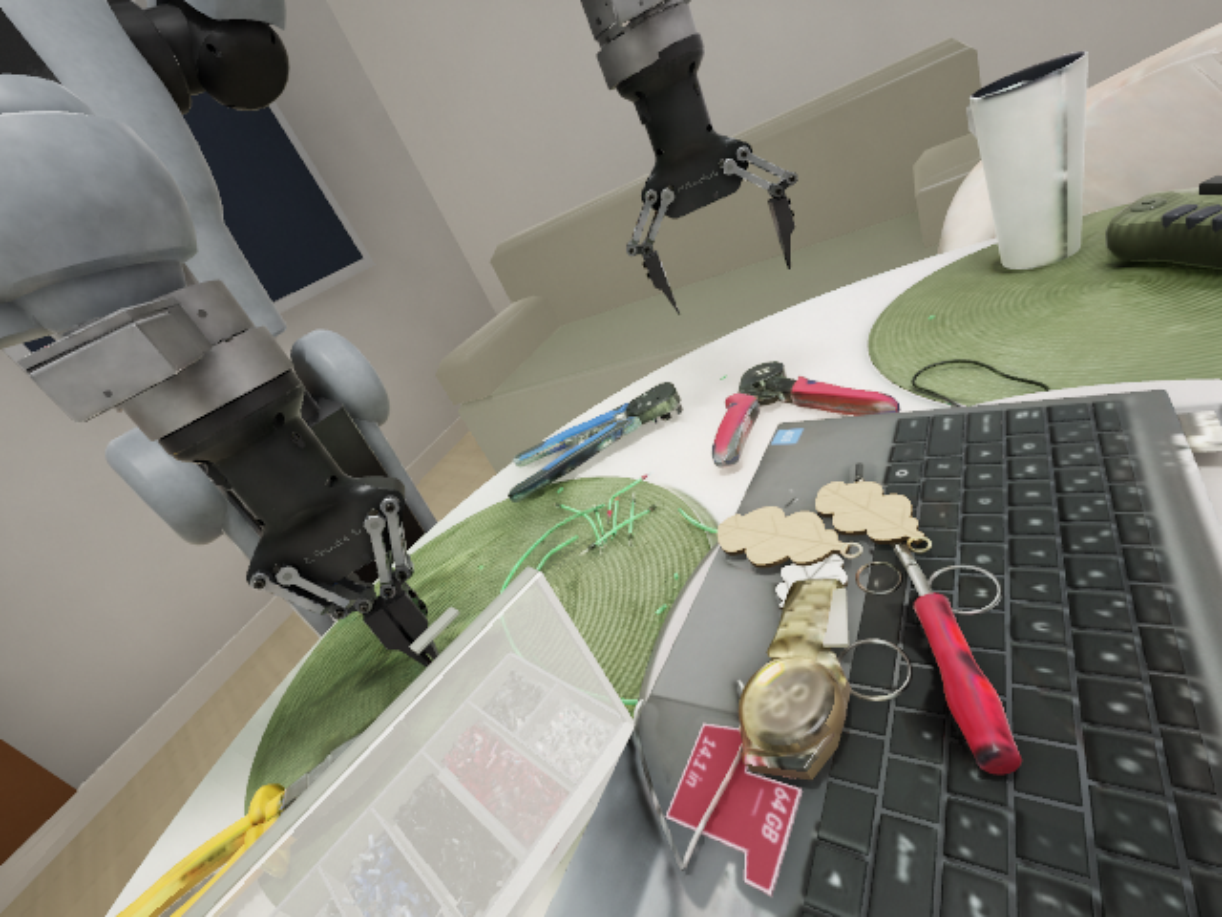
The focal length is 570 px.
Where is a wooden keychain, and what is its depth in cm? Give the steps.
Pixel: (770, 530)
Edge pixels: (717, 536), (838, 536)
Apparent span = 838 − 717 = 121 px
Physical span ≈ 6.6 cm
Distance from the camera = focal length × physical span / apparent span = 570 × 6.6 / 121 = 31.1 cm
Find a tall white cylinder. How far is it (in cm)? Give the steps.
Pixel: (1047, 128)
Edge pixels: (1027, 67), (1027, 269)
Apparent span = 269 − 67 = 202 px
Physical span ≈ 17.7 cm
Distance from the camera = focal length × physical span / apparent span = 570 × 17.7 / 202 = 49.9 cm
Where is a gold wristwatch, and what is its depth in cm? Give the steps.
Pixel: (776, 721)
Edge pixels: (761, 668), (849, 686)
Apparent span = √((849 − 761)² + (686 − 668)²) = 90 px
Physical span ≈ 3.4 cm
Distance from the camera = focal length × physical span / apparent span = 570 × 3.4 / 90 = 21.5 cm
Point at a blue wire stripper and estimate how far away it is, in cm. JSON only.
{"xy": [631, 417], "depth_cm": 59.6}
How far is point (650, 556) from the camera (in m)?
0.432
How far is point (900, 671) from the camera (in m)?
0.231
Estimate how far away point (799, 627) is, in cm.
25.1
